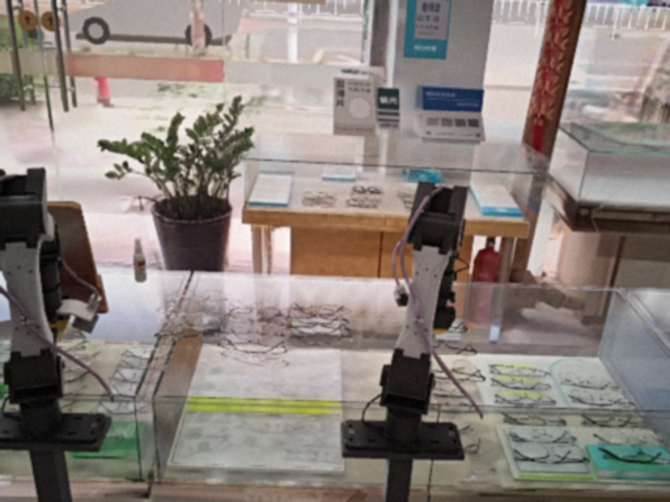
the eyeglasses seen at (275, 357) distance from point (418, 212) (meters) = 0.44
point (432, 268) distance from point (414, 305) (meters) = 0.07
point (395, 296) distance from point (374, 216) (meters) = 1.39
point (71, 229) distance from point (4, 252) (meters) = 0.43
